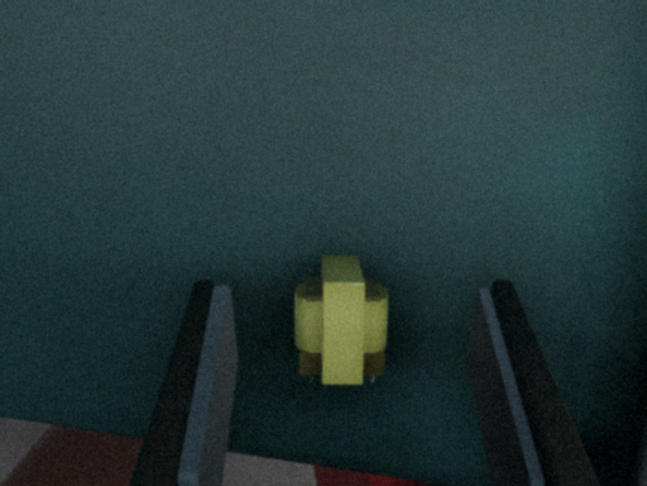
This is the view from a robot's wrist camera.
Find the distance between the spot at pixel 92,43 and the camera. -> 145 mm.
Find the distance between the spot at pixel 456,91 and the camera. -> 148 mm.
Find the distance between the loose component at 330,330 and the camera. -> 131 mm.
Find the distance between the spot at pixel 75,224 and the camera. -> 152 mm.
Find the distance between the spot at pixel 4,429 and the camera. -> 910 mm.
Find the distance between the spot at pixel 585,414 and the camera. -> 162 mm.
